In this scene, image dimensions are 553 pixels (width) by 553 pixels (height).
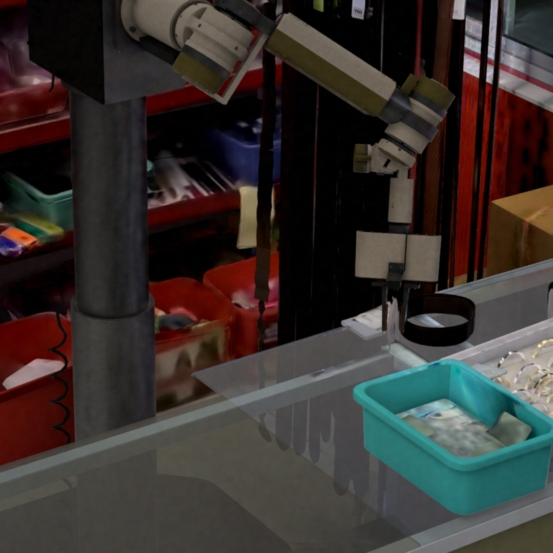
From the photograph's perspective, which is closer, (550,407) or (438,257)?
(550,407)

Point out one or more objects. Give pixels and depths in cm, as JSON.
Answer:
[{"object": "dark belt", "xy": [465, 308], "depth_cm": 383.3}, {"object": "teal basket", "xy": [452, 414], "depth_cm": 339.7}]

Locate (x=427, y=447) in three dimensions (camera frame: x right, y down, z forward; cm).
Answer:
(23.7, 26.7, 321.3)

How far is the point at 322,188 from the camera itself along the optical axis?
429.6 centimetres

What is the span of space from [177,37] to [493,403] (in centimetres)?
79.1

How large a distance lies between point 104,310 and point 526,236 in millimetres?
1312

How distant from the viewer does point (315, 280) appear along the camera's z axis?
4.401m

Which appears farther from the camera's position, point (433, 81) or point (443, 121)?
point (443, 121)

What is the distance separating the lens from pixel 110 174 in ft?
11.997

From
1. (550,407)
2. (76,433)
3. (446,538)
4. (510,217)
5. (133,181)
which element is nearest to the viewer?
(446,538)

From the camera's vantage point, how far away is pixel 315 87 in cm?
418.0

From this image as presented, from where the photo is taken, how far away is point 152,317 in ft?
12.576

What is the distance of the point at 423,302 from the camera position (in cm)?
384.4

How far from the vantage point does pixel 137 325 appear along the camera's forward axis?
3796 mm

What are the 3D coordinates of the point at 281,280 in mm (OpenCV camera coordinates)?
(11, 7, 4353)

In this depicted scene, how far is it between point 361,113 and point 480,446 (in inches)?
38.07

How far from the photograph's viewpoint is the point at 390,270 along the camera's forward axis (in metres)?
3.714

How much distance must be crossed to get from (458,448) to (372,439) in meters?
0.151
